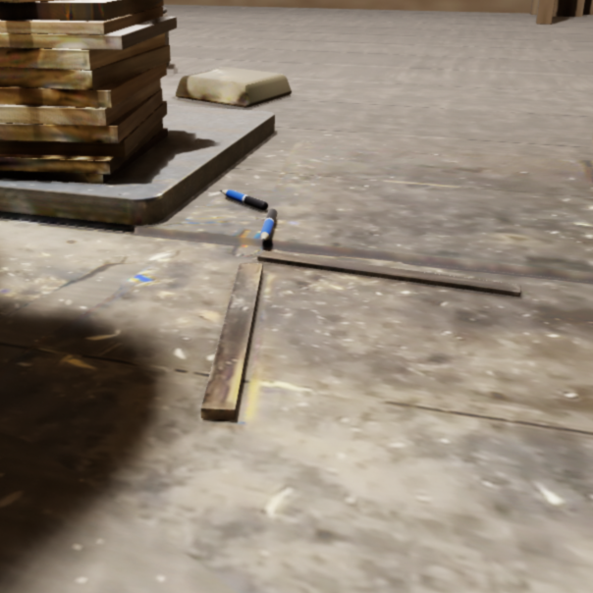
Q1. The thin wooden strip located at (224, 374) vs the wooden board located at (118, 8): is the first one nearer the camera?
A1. Yes.

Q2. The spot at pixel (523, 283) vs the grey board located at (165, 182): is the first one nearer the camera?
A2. Yes.

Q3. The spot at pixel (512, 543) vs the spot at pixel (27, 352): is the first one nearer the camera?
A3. Yes.

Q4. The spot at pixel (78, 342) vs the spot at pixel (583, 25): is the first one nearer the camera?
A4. Yes.

